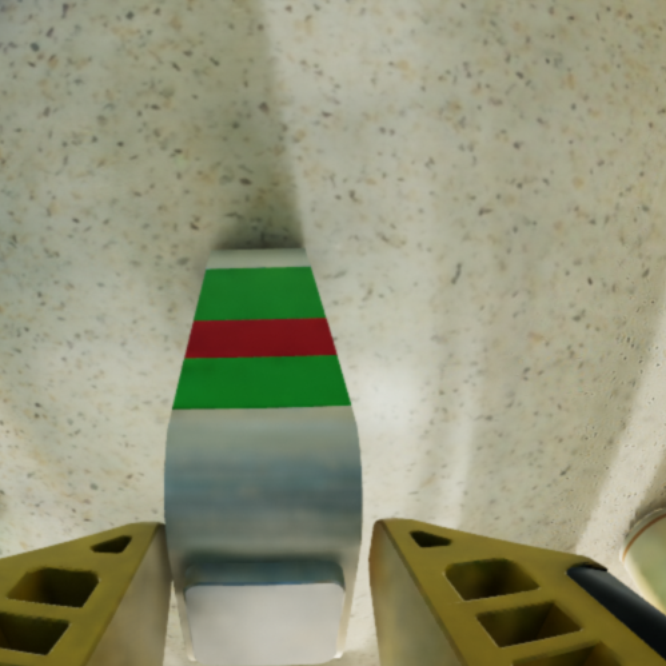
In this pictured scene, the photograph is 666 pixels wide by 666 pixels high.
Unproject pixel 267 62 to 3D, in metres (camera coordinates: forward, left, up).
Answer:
(0.158, 0.018, 0.083)

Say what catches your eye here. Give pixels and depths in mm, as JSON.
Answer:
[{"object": "block", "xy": [232, 538], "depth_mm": 85}]

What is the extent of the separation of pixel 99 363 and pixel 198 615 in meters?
0.130

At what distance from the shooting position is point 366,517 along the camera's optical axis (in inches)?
9.47

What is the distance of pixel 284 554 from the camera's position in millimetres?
87

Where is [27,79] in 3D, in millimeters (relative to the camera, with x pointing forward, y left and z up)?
(147, 96, 81)

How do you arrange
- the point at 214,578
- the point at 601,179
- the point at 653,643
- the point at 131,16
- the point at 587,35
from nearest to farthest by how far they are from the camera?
the point at 653,643 < the point at 214,578 < the point at 131,16 < the point at 587,35 < the point at 601,179

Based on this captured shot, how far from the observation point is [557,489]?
25.1 cm

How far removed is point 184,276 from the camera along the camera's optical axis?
184mm

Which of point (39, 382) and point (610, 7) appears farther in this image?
point (39, 382)

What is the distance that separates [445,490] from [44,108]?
21.8 centimetres

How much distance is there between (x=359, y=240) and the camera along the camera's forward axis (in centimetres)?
18.7

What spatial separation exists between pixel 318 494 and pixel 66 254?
0.135 metres

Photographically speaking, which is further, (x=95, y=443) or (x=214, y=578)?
(x=95, y=443)

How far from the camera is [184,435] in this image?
89 mm

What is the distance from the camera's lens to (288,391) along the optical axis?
0.102 meters

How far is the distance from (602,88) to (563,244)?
0.059m

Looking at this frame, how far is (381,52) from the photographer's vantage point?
161mm
